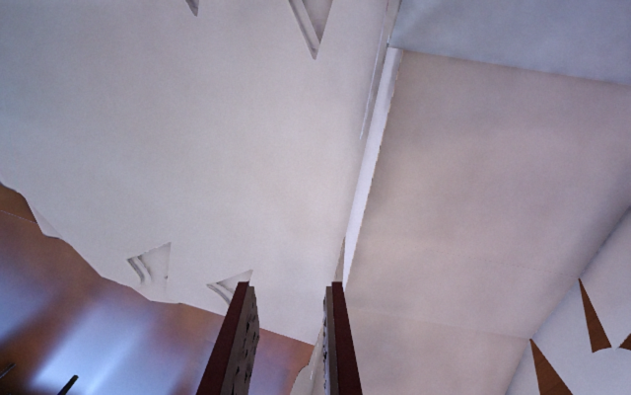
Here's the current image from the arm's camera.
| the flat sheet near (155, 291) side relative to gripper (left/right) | Left. |
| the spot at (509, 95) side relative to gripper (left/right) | Right. |
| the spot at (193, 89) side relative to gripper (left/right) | Left. |
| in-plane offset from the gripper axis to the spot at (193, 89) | Left 6.4 centimetres, then up 5.4 centimetres. |
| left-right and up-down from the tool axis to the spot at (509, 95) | Right 11.1 centimetres, then up 5.5 centimetres. |
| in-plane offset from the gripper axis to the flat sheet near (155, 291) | Left 13.4 centimetres, then down 12.0 centimetres. |
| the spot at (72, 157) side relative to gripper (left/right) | Left. |
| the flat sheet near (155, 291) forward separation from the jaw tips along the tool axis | 12.0 centimetres. |
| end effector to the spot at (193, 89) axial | 11.4 centimetres. |
